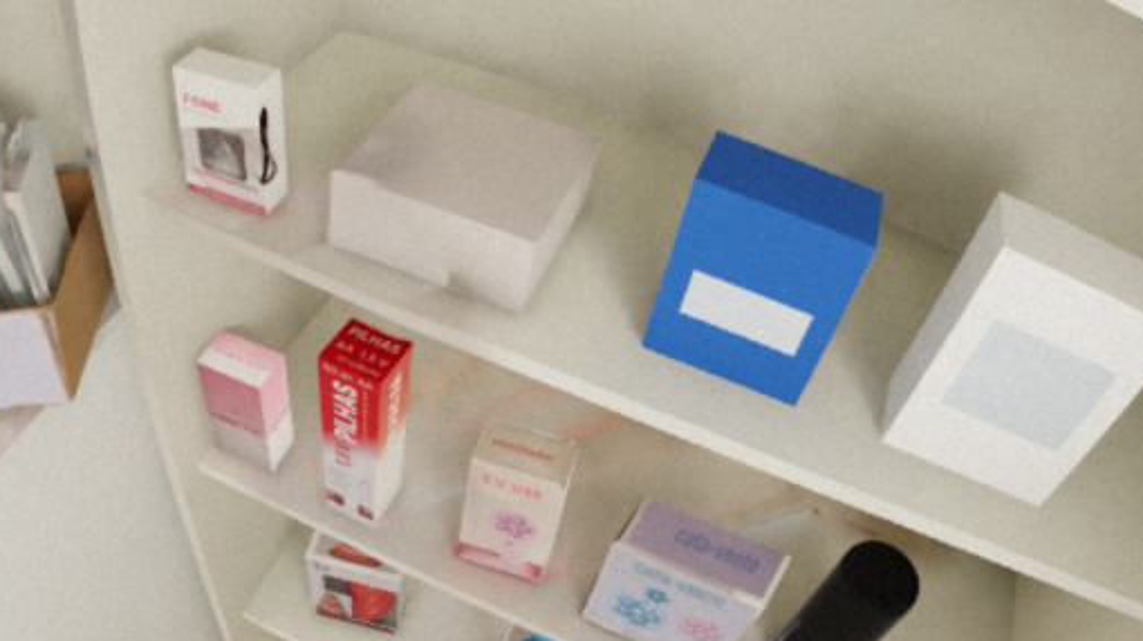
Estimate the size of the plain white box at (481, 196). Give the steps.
Real size ≈ 15.7 cm
Edge pixels: (352, 148), (568, 229)
Size in pixels = √((568 - 352)² + (229 - 148)²) = 231 px
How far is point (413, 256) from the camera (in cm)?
58.9
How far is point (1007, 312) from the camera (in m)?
0.46
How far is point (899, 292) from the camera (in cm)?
67.3
